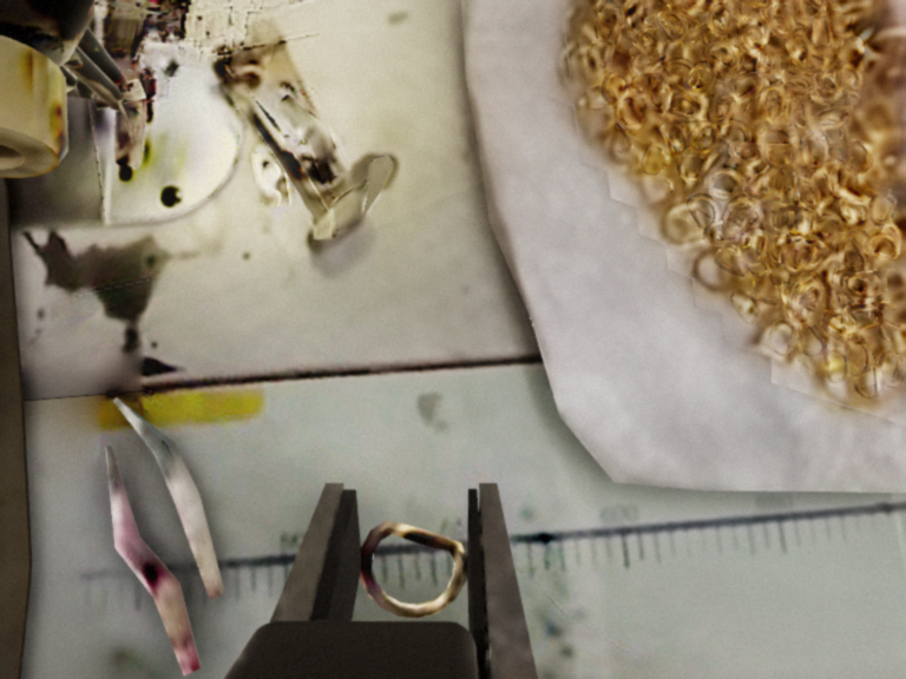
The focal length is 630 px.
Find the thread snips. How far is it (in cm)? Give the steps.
Pixel: (129, 544)
Edges: (109, 490), (198, 668)
Size in pixels = √((198 − 109)² + (668 − 490)²) = 199 px
True size ≈ 5.9 cm
Depth = focal length × true size / size in pixels = 630 × 5.9 / 199 = 18.7 cm
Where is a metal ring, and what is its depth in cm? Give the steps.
Pixel: (393, 527)
Edges: (360, 559), (462, 588)
Size in pixels = √((462 − 360)² + (588 − 559)²) = 106 px
True size ≈ 2.5 cm
Depth = focal length × true size / size in pixels = 630 × 2.5 / 106 = 14.9 cm
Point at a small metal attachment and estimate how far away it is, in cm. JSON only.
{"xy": [275, 167], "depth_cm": 20.7}
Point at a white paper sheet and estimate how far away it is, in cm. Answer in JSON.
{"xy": [709, 426], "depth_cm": 19.0}
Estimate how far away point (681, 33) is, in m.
0.216
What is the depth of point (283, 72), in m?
0.216
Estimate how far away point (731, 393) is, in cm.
19.6
